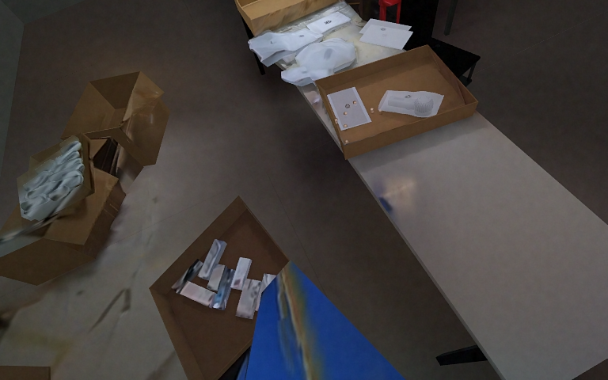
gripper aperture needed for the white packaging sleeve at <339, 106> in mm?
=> It measures about 106mm.
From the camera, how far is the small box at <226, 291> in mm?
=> It's 1222mm away.
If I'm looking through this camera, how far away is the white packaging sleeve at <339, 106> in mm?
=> Somewhere near 1102mm.
